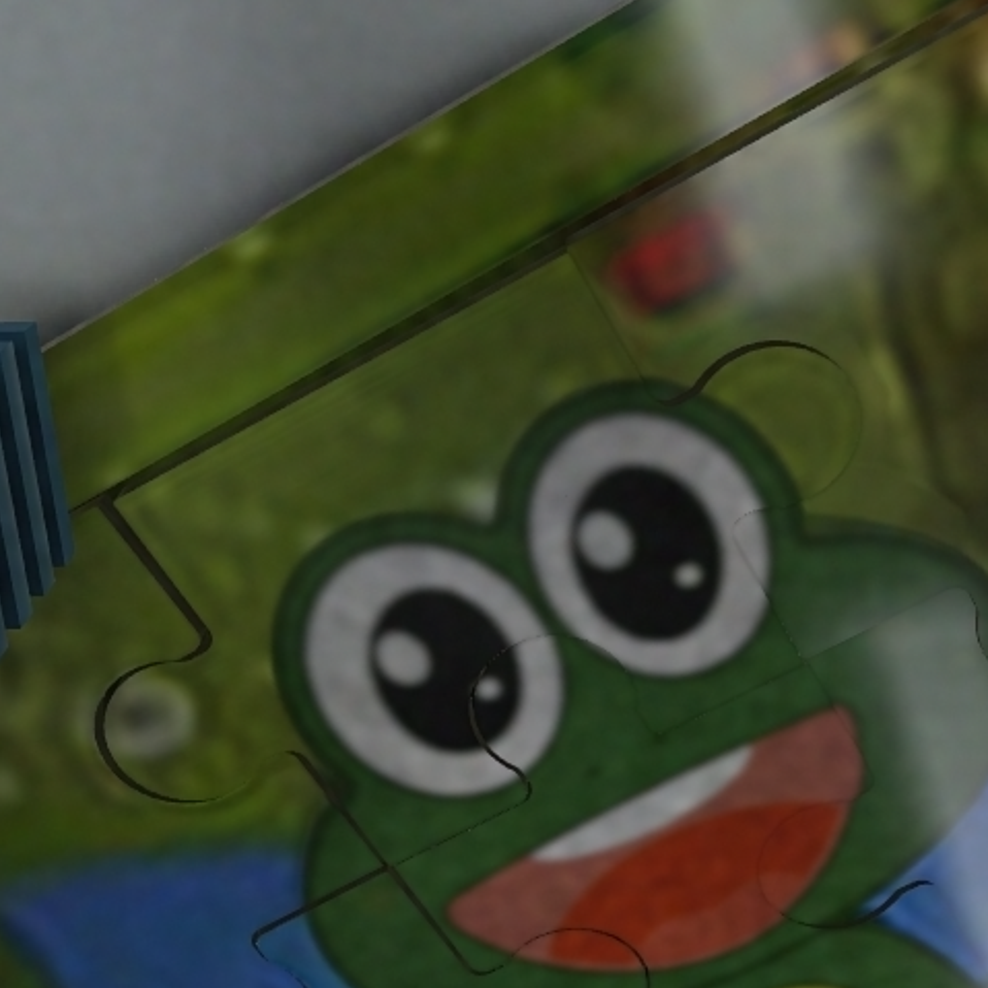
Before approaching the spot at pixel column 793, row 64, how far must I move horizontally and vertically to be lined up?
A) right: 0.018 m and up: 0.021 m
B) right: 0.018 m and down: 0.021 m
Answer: A) right: 0.018 m and up: 0.021 m
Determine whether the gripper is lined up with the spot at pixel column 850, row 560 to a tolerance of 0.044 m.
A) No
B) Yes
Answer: B) Yes
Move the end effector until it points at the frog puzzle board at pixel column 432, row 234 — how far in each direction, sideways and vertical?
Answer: left: 0.009 m and up: 0.009 m
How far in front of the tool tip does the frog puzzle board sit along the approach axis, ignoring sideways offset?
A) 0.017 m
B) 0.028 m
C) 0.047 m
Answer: A) 0.017 m
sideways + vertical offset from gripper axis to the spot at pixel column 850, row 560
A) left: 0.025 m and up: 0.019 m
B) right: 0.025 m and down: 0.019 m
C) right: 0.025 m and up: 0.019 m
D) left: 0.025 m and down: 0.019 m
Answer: B) right: 0.025 m and down: 0.019 m
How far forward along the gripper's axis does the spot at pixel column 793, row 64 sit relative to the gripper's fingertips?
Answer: 0.017 m
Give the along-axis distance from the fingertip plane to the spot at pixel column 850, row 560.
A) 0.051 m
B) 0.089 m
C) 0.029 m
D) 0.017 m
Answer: D) 0.017 m
